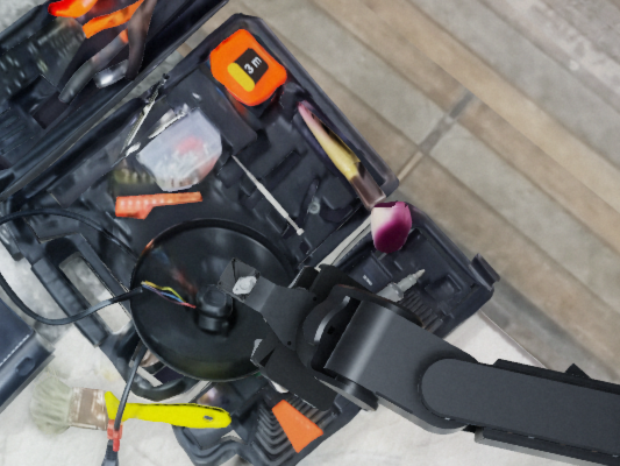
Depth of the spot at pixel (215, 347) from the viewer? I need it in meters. Approx. 1.131m
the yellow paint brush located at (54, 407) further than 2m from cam No
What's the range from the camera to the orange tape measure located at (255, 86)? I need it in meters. Approx. 1.211m
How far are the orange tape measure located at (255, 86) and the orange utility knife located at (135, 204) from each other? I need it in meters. Approx. 0.164m
